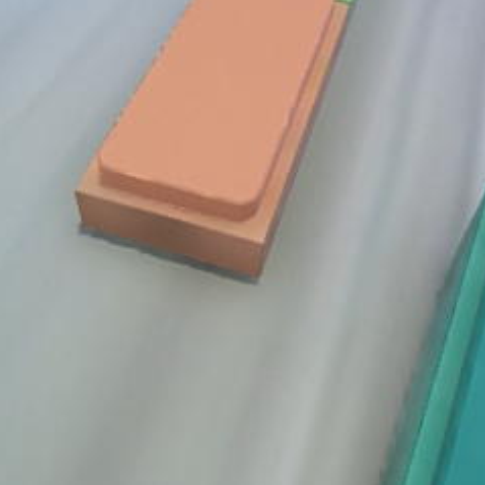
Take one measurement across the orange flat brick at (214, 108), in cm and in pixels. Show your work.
Physical span ≈ 3.1 cm
Endpoints: (140, 83), (308, 142)
Apparent span = √((308 - 140)² + (142 - 83)²) = 178 px
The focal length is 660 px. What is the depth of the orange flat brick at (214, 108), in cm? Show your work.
Distance = focal length × physical span / apparent span = 660 × 3.1 / 178 = 11.5 cm
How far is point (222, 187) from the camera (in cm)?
9.8
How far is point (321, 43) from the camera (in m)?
0.125
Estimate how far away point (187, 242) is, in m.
0.104
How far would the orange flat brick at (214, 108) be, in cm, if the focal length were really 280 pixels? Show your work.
Distance = focal length × physical span / apparent span = 280 × 3.1 / 178 = 4.9 cm
